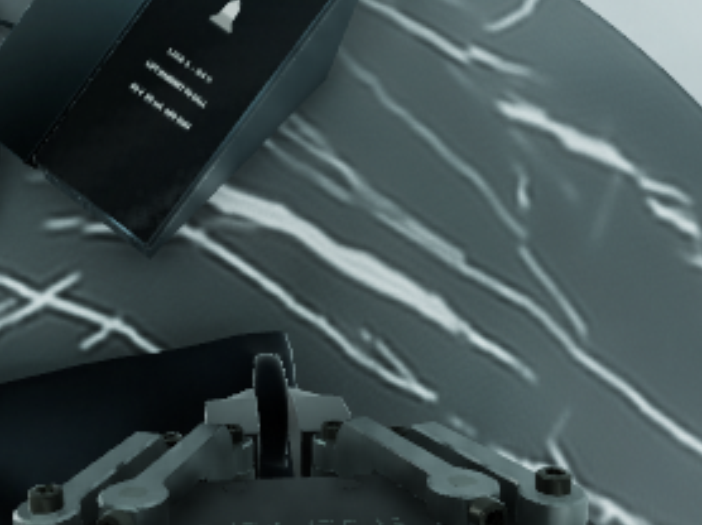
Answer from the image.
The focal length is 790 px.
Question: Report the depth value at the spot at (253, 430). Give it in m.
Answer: 0.171 meters

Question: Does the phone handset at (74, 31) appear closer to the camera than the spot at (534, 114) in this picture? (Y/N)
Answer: Y

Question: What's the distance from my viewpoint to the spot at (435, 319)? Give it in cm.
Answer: 40.3 centimeters

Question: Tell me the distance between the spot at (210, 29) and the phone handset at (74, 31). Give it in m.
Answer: 0.064 meters

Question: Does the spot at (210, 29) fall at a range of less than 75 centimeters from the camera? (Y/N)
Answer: Y

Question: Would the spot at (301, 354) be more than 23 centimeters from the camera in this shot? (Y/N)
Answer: Y

